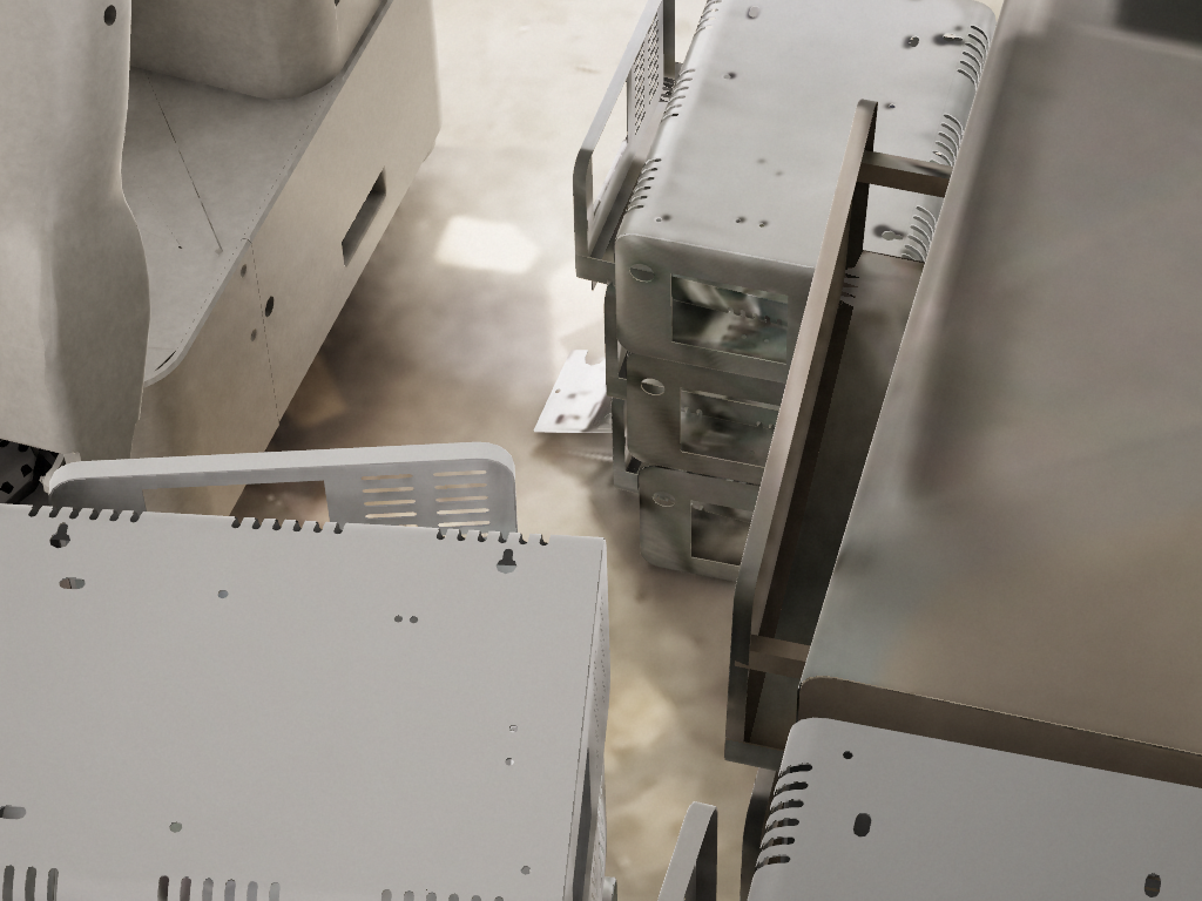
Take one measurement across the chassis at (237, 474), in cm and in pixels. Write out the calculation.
Physical size: about 18.3 cm
Edges: (68, 464), (516, 492)
Apparent size = sqrt((516 - 68)^2 + (492 - 464)^2) = 449 px
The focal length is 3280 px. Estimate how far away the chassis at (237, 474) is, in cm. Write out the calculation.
Depth = focal length * physical size / apparent size = 3280 * 18.3 / 449 = 133.7 cm
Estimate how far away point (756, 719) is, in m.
1.567
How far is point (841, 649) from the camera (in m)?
1.344
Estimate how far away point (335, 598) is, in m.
1.282
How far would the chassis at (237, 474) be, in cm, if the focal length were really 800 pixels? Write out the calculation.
Depth = focal length * physical size / apparent size = 800 * 18.3 / 449 = 32.6 cm
